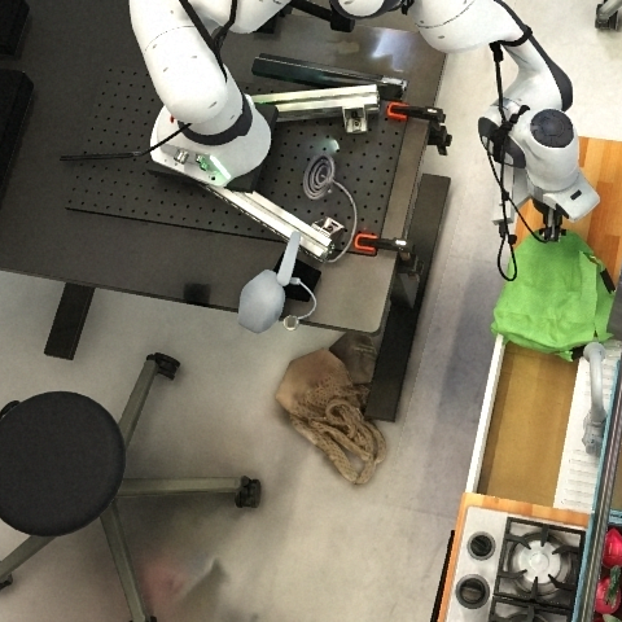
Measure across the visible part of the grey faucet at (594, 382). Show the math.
True span ≈ 14.1 cm
Opposite edges: (594, 342), (594, 422)
Span in pixels = 422 - 342 = 80 px
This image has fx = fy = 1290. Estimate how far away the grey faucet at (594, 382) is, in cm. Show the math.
Depth = focal length × true span / span in pixels = 1290 × 14.1 / 80 = 227.4 cm
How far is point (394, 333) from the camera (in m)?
2.992
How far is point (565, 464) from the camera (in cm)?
230.1
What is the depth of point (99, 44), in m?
2.549
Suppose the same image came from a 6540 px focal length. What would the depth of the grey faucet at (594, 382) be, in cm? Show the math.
Depth = focal length × true span / span in pixels = 6540 × 14.1 / 80 = 1152.7 cm
